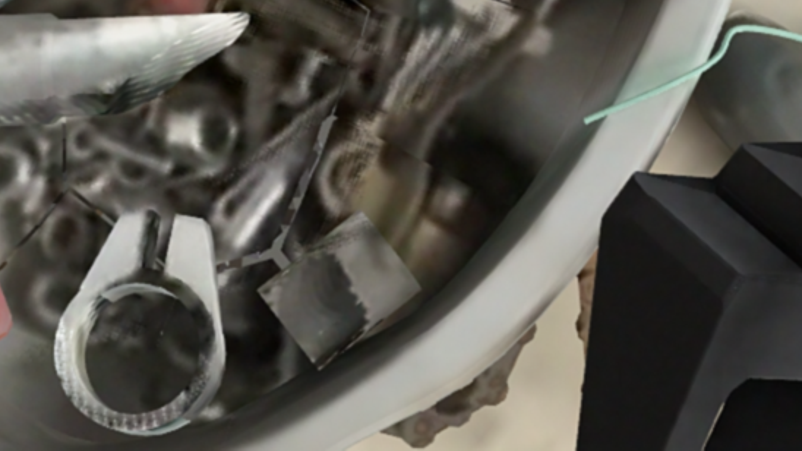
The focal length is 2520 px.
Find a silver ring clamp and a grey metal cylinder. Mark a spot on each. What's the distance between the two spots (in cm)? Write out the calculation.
Silver ring clamp: at (129, 252), depth ≈ 54.5 cm
Grey metal cylinder: at (90, 53), depth ≈ 54.8 cm
Gap in the image plane ≈ 4.4 cm
Depth gap = 54.8 - 54.5 = 0.3 cm
Total distance = sqrt(gap in the image plane^2 + depth gap^2) = sqrt(4.4^2 + 0.3^2) = 4.4 cm
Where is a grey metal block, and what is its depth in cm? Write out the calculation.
Position in the image: (356, 276)
Edges: (287, 330), (392, 248)
Span in the image = sqrt((392 - 287)^2 + (330 - 248)^2) = 133 px
Physical span ≈ 2.8 cm
Distance = focal length * physical span / span in the image = 2520 * 2.8 / 133 = 53.1 cm
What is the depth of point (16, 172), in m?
0.564
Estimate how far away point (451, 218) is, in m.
0.560
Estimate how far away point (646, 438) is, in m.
0.288
